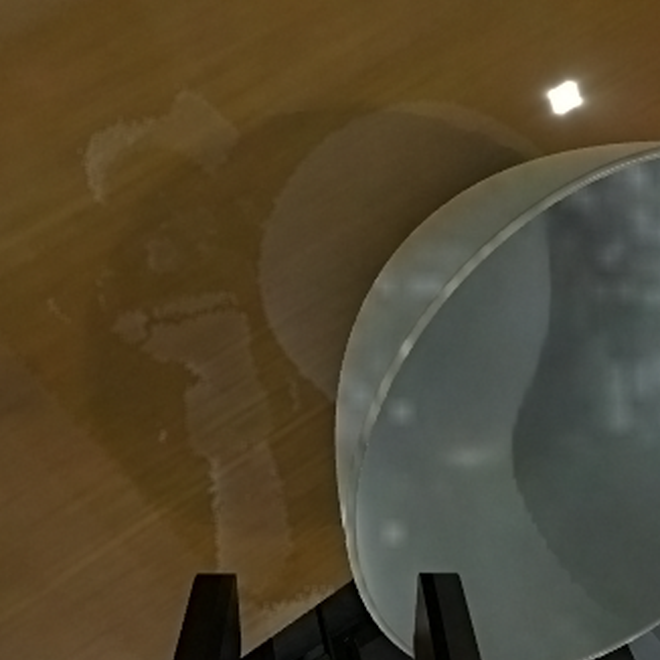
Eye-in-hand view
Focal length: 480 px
1. In this picture, how far from the camera is the surface at (460, 381)? In cm, please. Roughly is fine. Use a full sentence.
From the viewpoint of this photo, the surface at (460, 381) is 22 cm away.
2. Compare the depth of the surface at (644, 183) and the surface at (409, 517). Which is farther? Use a full sentence.
Between the surface at (644, 183) and the surface at (409, 517), the more distant from the lens is the surface at (409, 517).
3. From the camera, how far is the grey bowl located at (573, 434)? In cm, please. Roughly is fine. Use a full sentence.
The grey bowl located at (573, 434) appears at a camera distance of 24 cm.
4. which is deeper the surface at (573, 545) or the surface at (337, 638)
Use a full sentence.
Of the pair the surface at (573, 545) and the surface at (337, 638), the one farther out is the surface at (337, 638).
5. The surface at (499, 235) nearer to the lens than the surface at (638, 231)? (yes/no)
Yes
6. What's the straight distance from the grey bowl located at (573, 434) over to the surface at (638, 231)? In cm, please. Roughly is fine. Use a full sentence.
The 3D distance between the grey bowl located at (573, 434) and the surface at (638, 231) comes to 10 cm.
